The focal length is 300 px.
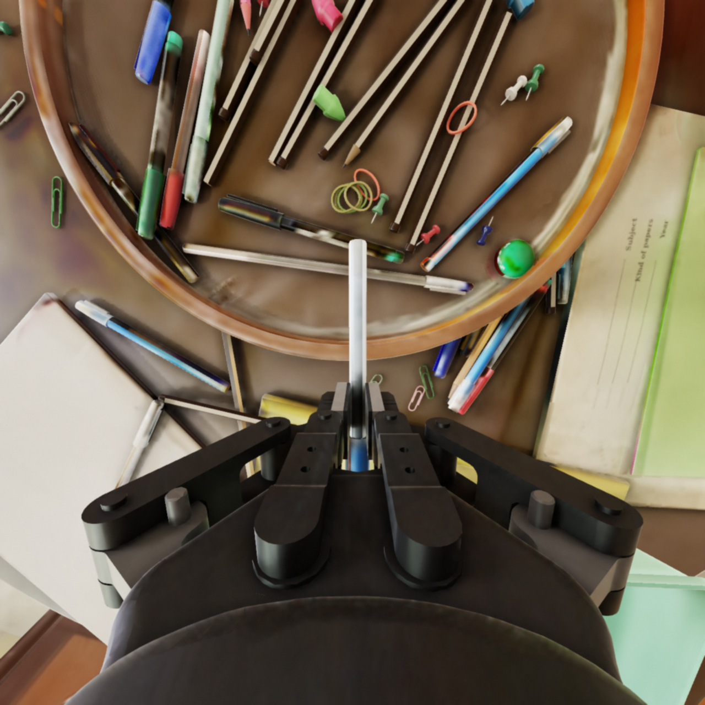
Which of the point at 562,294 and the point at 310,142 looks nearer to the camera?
the point at 310,142

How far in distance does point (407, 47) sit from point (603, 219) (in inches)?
7.92

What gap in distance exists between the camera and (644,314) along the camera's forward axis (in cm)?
26.1

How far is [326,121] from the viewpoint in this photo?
0.230 m

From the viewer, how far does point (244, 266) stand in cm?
24.6

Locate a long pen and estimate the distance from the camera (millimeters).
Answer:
[236, 256], 237 millimeters

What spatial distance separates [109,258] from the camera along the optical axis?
0.263m

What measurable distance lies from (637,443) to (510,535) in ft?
1.025

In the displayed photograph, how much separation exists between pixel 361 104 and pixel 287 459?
9.97 inches

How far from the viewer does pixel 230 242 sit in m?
0.243

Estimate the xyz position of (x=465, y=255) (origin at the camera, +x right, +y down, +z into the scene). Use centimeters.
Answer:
(9.1, -7.9, 24.5)

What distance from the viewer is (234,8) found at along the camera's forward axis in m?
0.218

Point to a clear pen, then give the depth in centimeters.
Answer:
[356, 251], 14.5 centimeters

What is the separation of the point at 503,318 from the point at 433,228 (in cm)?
10.4

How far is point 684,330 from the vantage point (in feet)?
0.849

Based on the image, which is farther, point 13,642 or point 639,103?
point 13,642

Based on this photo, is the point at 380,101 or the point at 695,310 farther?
the point at 695,310

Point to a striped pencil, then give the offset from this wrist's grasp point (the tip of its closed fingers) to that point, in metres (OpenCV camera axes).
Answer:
(434, 194), offset (0.059, -0.147, 0.078)

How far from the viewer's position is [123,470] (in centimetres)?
27.0

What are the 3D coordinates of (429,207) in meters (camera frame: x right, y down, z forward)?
(0.059, -0.111, 0.232)
